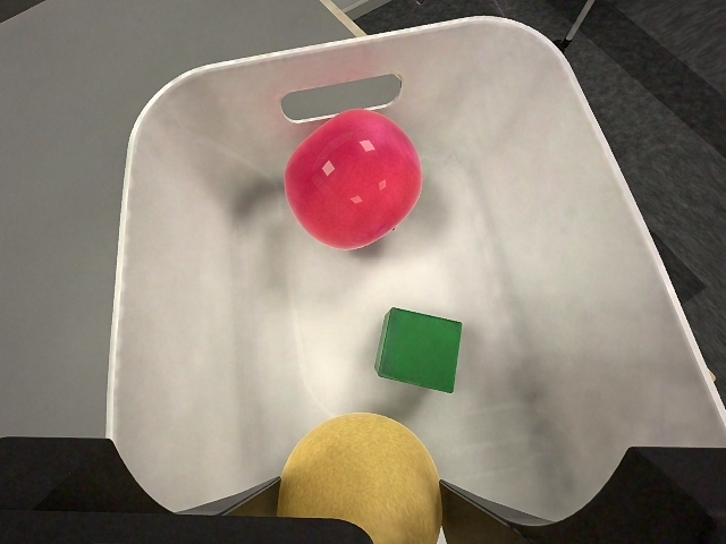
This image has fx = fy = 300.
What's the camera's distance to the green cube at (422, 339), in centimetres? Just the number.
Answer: 16.2
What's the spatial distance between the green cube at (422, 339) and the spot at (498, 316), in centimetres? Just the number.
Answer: 7.4
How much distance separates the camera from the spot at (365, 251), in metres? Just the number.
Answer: 0.217
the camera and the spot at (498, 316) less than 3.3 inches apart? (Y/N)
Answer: N
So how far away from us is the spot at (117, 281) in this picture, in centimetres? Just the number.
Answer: 11.4
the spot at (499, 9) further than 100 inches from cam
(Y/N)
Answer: N
